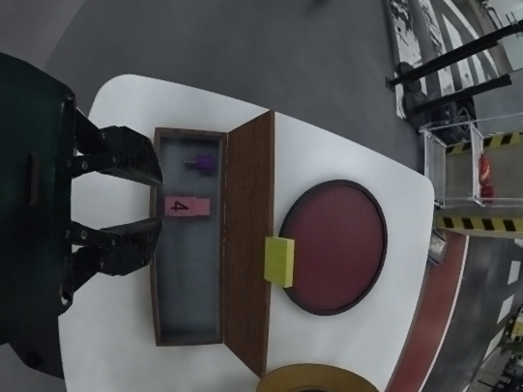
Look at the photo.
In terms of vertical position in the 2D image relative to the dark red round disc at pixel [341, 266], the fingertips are further up.
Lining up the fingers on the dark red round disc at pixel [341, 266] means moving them 19.6 cm to the right and 8.8 cm down.
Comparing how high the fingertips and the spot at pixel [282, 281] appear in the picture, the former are higher.
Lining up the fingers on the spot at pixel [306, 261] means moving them 14.3 cm to the right and 7.4 cm down.
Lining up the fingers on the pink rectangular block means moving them 0.2 cm to the right and 0.8 cm down.
